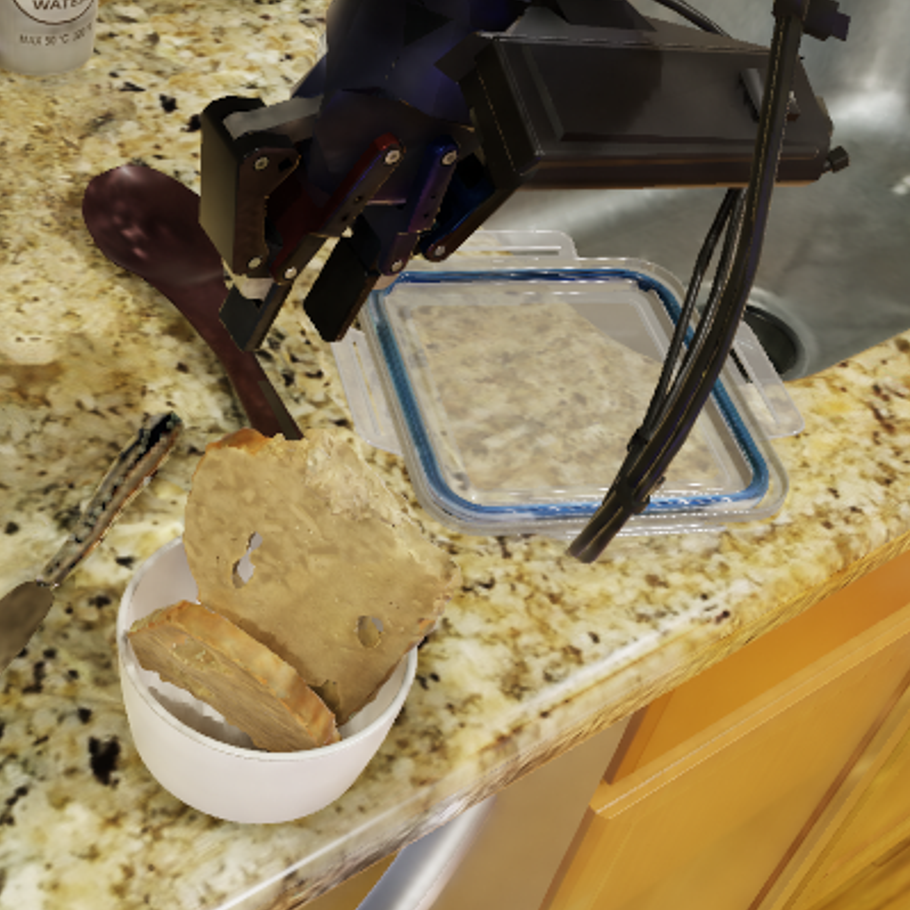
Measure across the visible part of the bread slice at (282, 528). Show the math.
Actual size ≈ 10.0 cm
Edge pixels: (203, 455), (412, 649)
Size in the image = √((412 − 203)² + (649 − 455)²) = 285 px
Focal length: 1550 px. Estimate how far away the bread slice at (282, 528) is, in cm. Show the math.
Depth = focal length × actual size ÷ size in the image = 1550 × 10.0 ÷ 285 = 54.4 cm
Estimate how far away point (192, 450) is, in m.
0.689
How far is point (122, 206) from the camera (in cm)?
79.7
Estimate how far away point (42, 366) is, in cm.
71.4
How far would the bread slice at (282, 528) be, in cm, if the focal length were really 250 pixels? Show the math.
Depth = focal length × actual size ÷ size in the image = 250 × 10.0 ÷ 285 = 8.8 cm
